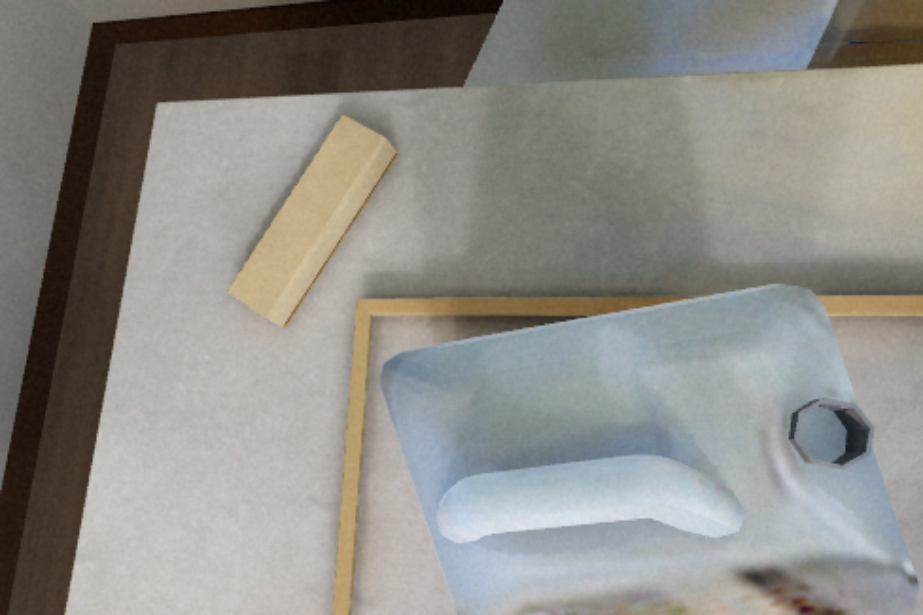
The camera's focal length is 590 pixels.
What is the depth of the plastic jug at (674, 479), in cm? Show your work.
Real size ≈ 16.1 cm
Edges: (425, 524), (871, 445)
Apparent size = √((871 - 425)² + (524 - 445)²) = 453 px
Depth = focal length × real size / apparent size = 590 × 16.1 / 453 = 21.0 cm
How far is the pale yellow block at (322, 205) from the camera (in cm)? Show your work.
Real size ≈ 17.4 cm
Edges: (255, 310), (372, 130)
Apparent size = √((372 - 255)² + (310 - 130)²) = 215 px
Depth = focal length × real size / apparent size = 590 × 17.4 / 215 = 47.7 cm
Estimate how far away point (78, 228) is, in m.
1.688
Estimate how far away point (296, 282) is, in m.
0.481
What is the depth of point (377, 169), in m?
0.487
